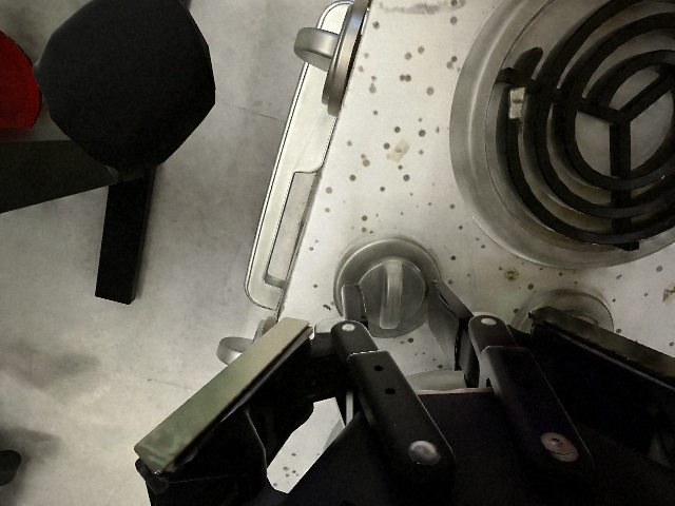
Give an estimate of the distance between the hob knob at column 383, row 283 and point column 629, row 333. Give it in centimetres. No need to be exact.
The real-world distance between the hob knob at column 383, row 283 and point column 629, row 333 is approximately 14 centimetres.
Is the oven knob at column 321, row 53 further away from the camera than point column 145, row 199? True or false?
false
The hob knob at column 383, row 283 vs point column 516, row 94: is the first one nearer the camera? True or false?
false
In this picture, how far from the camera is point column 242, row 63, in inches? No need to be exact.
Point column 242, row 63 has a depth from the camera of 26 inches.
